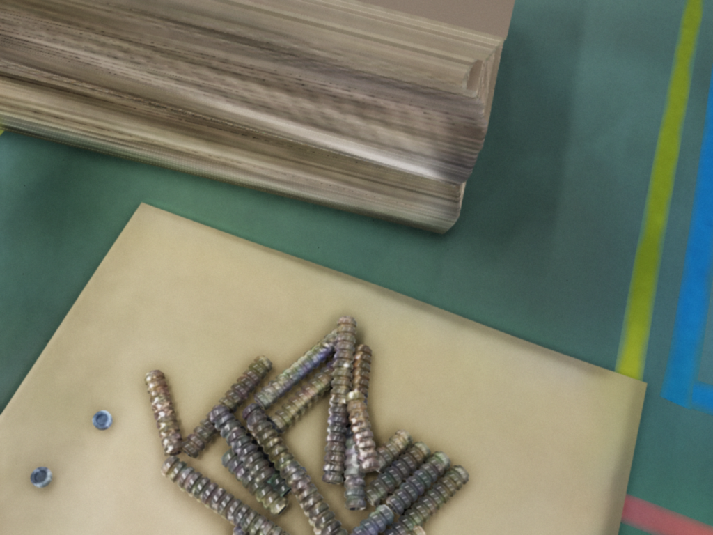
The camera depth at the ribbed rod at [393, 446] is 40 centimeters.
The camera depth at the spot at [110, 467] is 40 centimeters.
The camera depth at the spot at [580, 295] is 48 centimeters.
The camera depth at the spot at [466, 65] is 32 centimeters.
The camera depth at the spot at [305, 340] is 44 centimeters.
